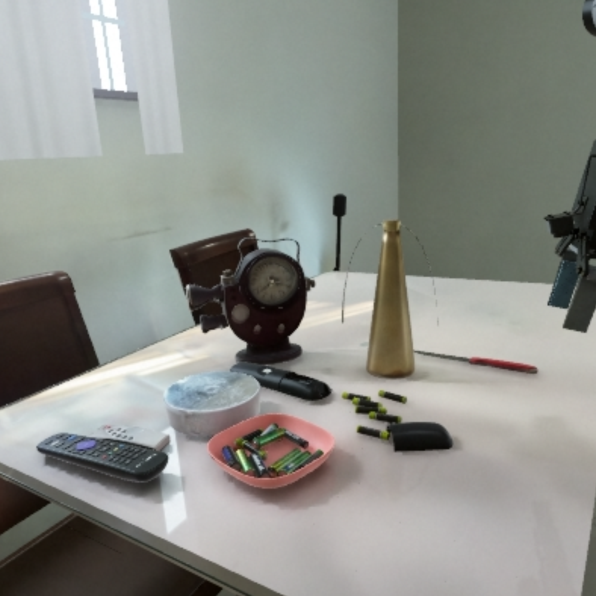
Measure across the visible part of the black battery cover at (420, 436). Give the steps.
Real size ≈ 7.1 cm
Edge pixels: (393, 437), (450, 435)
Size in the image = √((450 - 393)² + (437 - 435)²) = 57 px
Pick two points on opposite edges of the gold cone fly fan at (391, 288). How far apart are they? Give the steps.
Real size ≈ 25.6 cm
Edge pixels: (391, 219), (391, 379)
Size in the image = 379 - 219 = 160 px
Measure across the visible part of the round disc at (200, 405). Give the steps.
Real size ≈ 13.4 cm
Edge pixels: (166, 412), (260, 393)
Size in the image = √((260 - 166)² + (412 - 393)²) = 96 px
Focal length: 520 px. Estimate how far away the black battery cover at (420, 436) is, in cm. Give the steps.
Distance = focal length · real size / size in the image = 520 · 7.1 / 57 = 64.8 cm
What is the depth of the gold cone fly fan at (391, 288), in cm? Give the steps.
Distance = focal length · real size / size in the image = 520 · 25.6 / 160 = 83.2 cm
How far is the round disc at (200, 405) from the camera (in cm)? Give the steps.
Distance = focal length · real size / size in the image = 520 · 13.4 / 96 = 72.6 cm
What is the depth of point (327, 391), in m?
0.807
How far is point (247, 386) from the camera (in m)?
0.769
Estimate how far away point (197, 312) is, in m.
1.408
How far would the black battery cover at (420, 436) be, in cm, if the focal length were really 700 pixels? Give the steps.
Distance = focal length · real size / size in the image = 700 · 7.1 / 57 = 87.2 cm
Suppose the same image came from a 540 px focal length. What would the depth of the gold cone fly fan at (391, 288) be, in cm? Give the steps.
Distance = focal length · real size / size in the image = 540 · 25.6 / 160 = 86.4 cm
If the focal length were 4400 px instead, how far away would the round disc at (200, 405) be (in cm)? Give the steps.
Distance = focal length · real size / size in the image = 4400 · 13.4 / 96 = 614.2 cm
